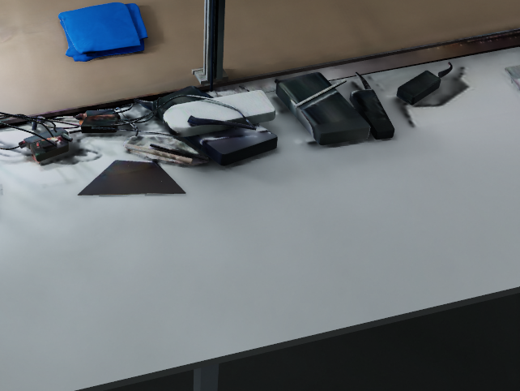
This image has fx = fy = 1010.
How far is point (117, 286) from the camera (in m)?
2.105
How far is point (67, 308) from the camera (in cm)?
206.5
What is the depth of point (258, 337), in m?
2.027
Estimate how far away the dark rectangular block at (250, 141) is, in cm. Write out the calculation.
Physical size ≈ 17.8 cm
Edge pixels: (202, 151), (277, 137)
Size in pixels = √((277 − 202)² + (151 − 137)²) = 76 px
Distance from the camera = focal length × physical size / size in pixels = 1010 × 17.8 / 76 = 236.6 cm
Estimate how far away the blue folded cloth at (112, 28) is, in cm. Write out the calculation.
Physical size ≈ 20.4 cm
Edge pixels: (66, 37), (144, 23)
Size in pixels = √((144 − 66)² + (37 − 23)²) = 79 px
Distance from the camera = focal length × physical size / size in pixels = 1010 × 20.4 / 79 = 260.8 cm
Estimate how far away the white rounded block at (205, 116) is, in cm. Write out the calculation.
Physical size ≈ 8.5 cm
Edge pixels: (202, 99), (208, 133)
Size in pixels = √((208 − 202)² + (133 − 99)²) = 35 px
Distance from the camera = focal length × physical size / size in pixels = 1010 × 8.5 / 35 = 245.3 cm
